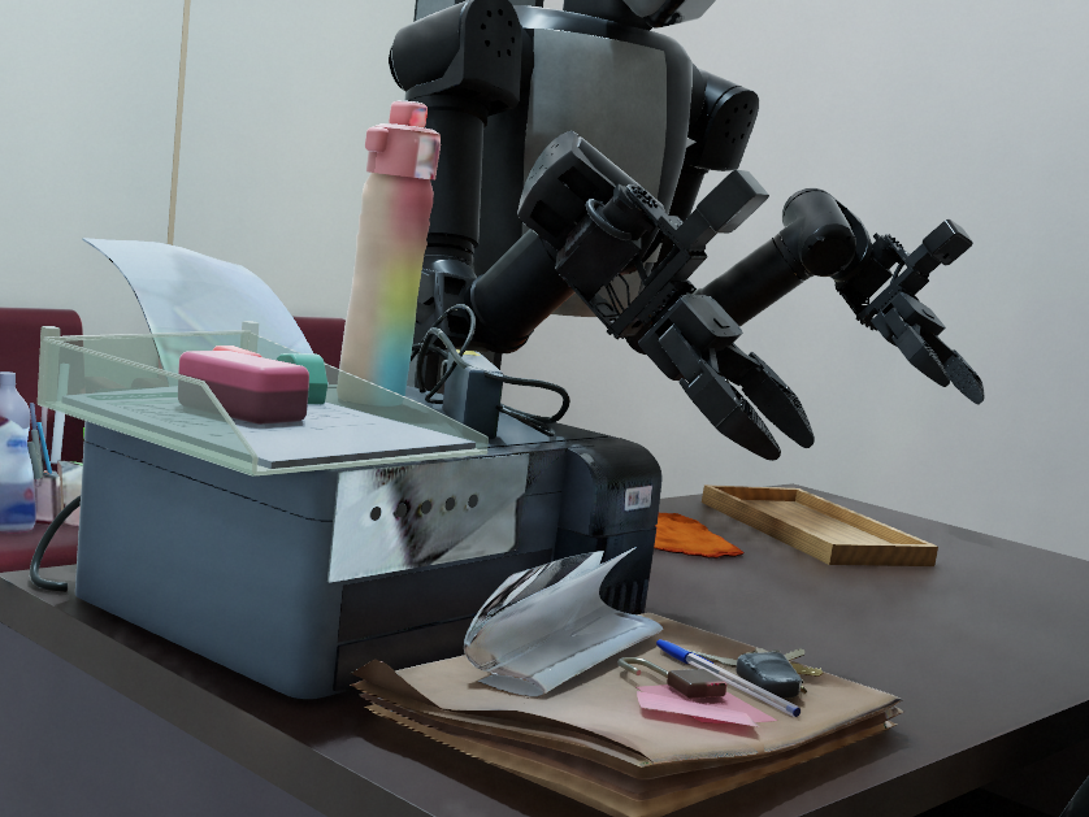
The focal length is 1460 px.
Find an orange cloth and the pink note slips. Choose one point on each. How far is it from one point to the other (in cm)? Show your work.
Orange cloth: pixel (677, 531), depth ≈ 174.8 cm
Pink note slips: pixel (671, 704), depth ≈ 103.5 cm
Difference across the image ≈ 15.3 cm
Depth difference = 174.8 - 103.5 = 71.3 cm
Total distance = √(difference across the image² + depth difference²) = √(15.3² + 71.3²) = 72.9 cm
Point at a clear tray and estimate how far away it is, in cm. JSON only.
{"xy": [129, 389], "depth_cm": 106.0}
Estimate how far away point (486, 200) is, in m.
1.72
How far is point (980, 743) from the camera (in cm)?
115.6
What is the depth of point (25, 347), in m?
2.96
